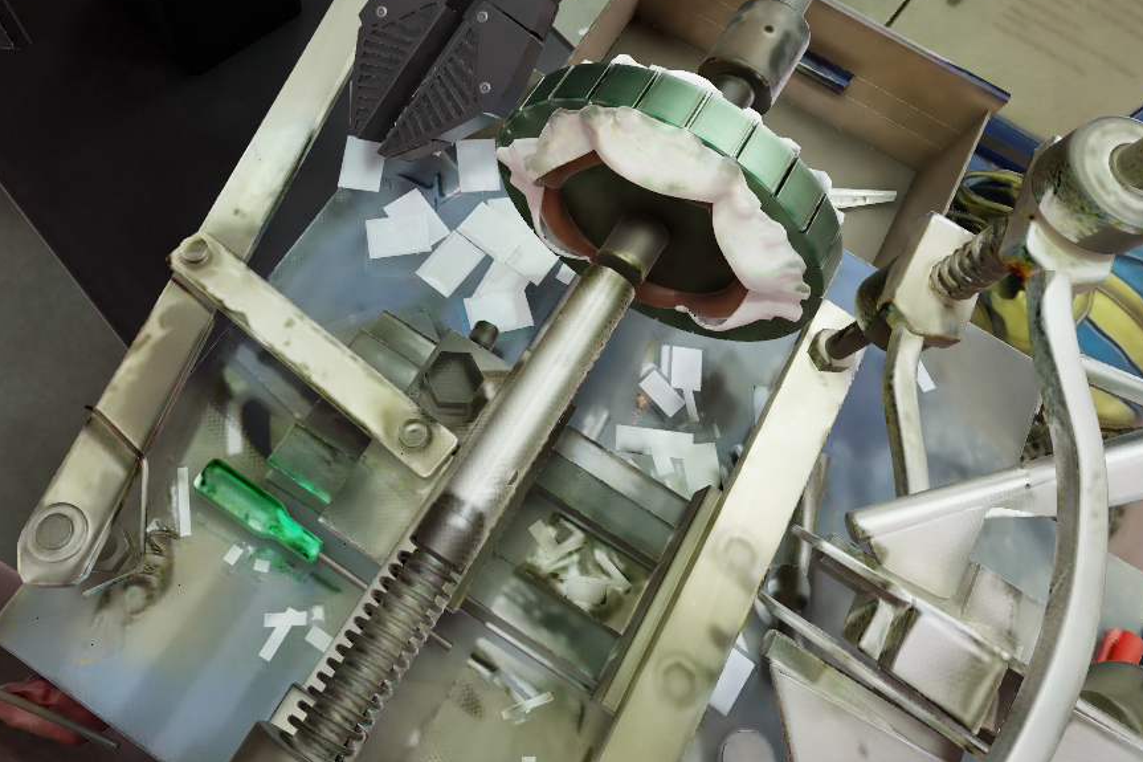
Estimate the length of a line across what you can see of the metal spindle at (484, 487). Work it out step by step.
Physical size ≈ 14.9 cm
Opposite edges: (307, 757), (660, 222)
Size in the image = sqrt((660 - 307)^2 + (757 - 222)^2) = 641 px
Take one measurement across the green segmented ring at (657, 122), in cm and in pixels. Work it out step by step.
Physical size ≈ 9.2 cm
Opposite edges: (522, 99), (824, 295)
Size in the image = sqrt((824 - 522)^2 + (295 - 99)^2) = 360 px
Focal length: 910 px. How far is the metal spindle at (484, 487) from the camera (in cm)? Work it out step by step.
Depth = focal length * physical size / size in the image = 910 * 14.9 / 641 = 21.2 cm
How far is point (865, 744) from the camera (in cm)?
20.4
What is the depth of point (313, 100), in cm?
39.3
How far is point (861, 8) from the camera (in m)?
1.087
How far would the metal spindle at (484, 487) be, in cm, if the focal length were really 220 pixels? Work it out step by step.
Depth = focal length * physical size / size in the image = 220 * 14.9 / 641 = 5.1 cm
